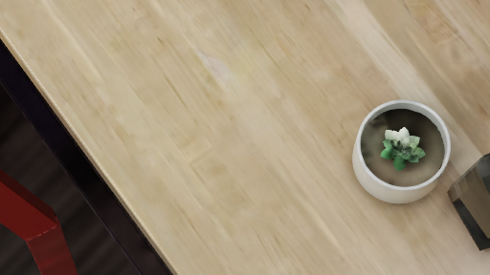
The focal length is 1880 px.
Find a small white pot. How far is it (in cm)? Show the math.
Pixel: (416, 147)
Edges: (377, 198), (423, 105)
Span in pixels = √((423 − 377)² + (198 − 105)²) = 104 px
Actual span ≈ 9.2 cm
Depth = focal length × actual span / span in pixels = 1880 × 9.2 / 104 = 166.3 cm
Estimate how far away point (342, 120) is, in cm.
167.7
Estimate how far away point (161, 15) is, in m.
1.703
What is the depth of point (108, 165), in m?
1.670
